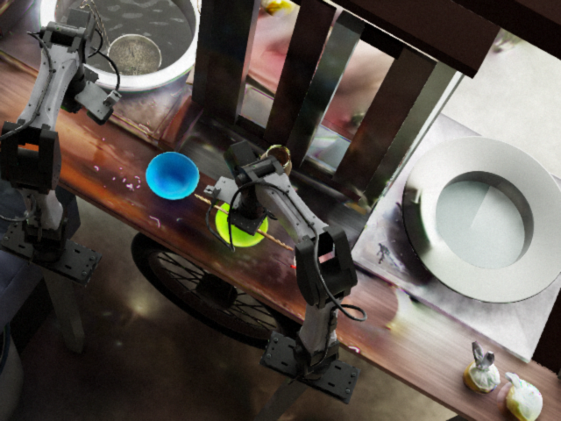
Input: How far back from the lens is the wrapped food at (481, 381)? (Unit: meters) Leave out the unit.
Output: 1.84
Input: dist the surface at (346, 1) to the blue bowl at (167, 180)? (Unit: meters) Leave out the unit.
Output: 0.70
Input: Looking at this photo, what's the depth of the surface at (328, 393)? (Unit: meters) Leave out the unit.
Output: 1.79
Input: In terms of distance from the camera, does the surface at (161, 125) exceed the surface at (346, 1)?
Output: yes
